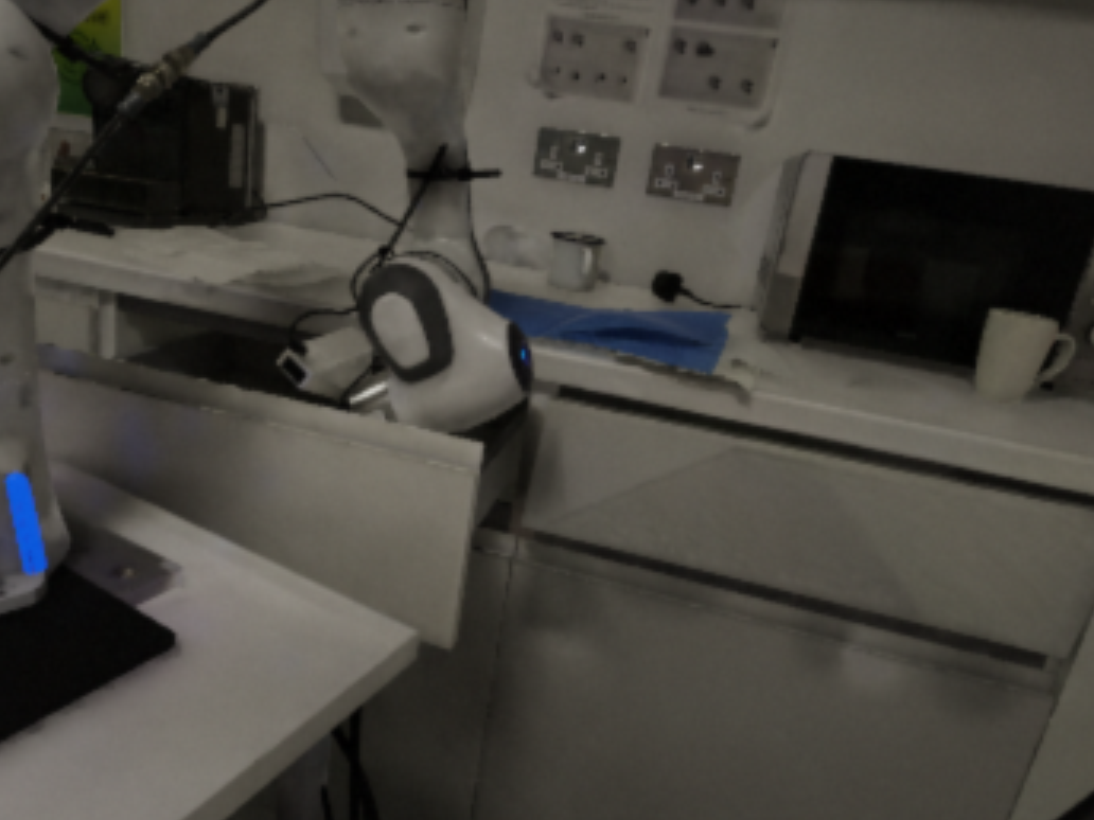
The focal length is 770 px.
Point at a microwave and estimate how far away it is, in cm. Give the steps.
Location: (844, 278)
Endpoints: (953, 365), (980, 175)
Size in the image = sqrt((980 - 953)**2 + (365 - 175)**2) = 192 px
Physical size ~ 23.8 cm
Distance from the camera = focal length * physical size / size in the image = 770 * 23.8 / 192 = 95.4 cm
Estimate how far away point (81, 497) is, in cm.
69.5
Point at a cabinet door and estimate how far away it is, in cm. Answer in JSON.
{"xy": [752, 802], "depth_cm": 92.9}
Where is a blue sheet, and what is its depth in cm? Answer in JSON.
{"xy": [707, 335], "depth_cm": 94.4}
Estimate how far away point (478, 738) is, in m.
1.01
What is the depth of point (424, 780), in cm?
104.6
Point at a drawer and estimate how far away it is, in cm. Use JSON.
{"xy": [624, 500], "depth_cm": 87.9}
